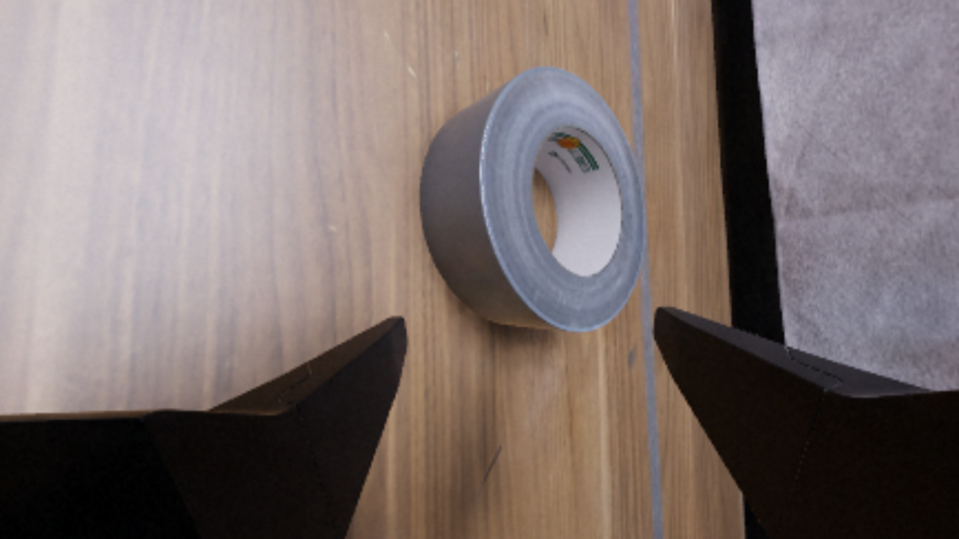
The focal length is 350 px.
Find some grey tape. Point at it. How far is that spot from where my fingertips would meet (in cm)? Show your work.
Where the fingertips would meet: at (529, 329), depth ≈ 11.1 cm
Grey tape: at (480, 224), depth ≈ 14.6 cm
Forward = object depth - fingertip depth = 14.6 - 11.1 = 3.5 cm
Right of the fingertips ≈ -1.6 cm
Down from the fingertips ≈ -3.7 cm
Straight-line distance = √(forward² + right² + down²) = √(3.5² + (-1.6)² + (-3.7)²) = 5.3 cm
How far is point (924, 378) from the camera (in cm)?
33.6
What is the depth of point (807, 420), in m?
0.060
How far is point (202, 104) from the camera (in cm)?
12.6
